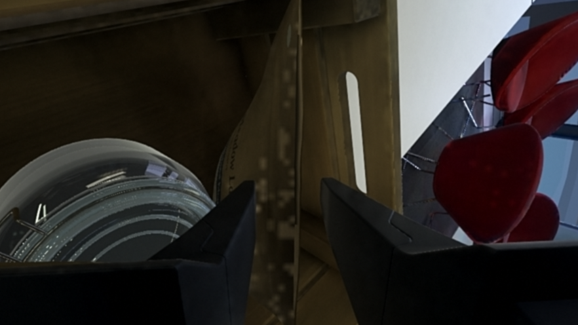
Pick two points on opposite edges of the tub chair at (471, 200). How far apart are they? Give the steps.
Real span ~ 60.4 cm
Endpoints: (471, 239), (473, 134)
Span in pixels = sqrt((473 - 471)**2 + (239 - 134)**2) = 105 px
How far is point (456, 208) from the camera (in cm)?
168.6
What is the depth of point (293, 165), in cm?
9.5
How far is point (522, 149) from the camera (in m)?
1.46
